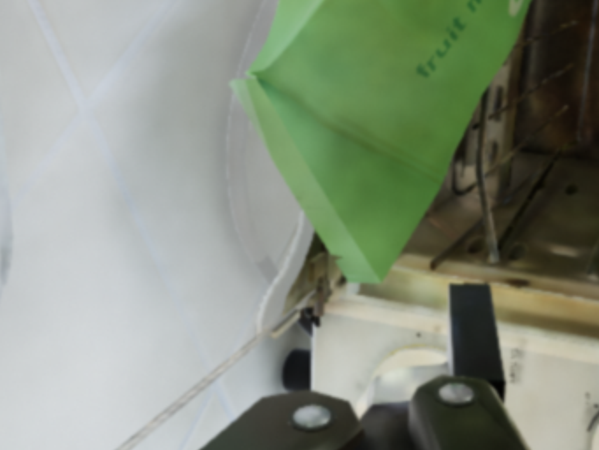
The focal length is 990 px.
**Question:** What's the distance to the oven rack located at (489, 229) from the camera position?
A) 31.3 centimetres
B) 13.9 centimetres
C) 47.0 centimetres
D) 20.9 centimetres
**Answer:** A) 31.3 centimetres

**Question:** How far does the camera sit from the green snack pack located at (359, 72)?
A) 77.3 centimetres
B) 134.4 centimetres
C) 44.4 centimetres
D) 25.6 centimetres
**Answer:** D) 25.6 centimetres

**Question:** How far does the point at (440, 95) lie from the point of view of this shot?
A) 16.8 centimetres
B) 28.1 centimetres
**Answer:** B) 28.1 centimetres

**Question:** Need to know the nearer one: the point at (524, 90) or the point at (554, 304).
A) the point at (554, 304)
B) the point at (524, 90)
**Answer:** A) the point at (554, 304)

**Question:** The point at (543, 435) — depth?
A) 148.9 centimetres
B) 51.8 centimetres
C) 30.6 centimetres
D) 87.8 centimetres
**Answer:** C) 30.6 centimetres

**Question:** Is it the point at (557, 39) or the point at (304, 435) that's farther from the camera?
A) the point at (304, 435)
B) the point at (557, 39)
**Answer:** B) the point at (557, 39)

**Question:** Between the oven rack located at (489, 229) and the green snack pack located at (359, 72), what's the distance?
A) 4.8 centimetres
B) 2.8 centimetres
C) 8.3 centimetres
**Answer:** C) 8.3 centimetres

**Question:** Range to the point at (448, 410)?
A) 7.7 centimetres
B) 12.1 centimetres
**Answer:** B) 12.1 centimetres

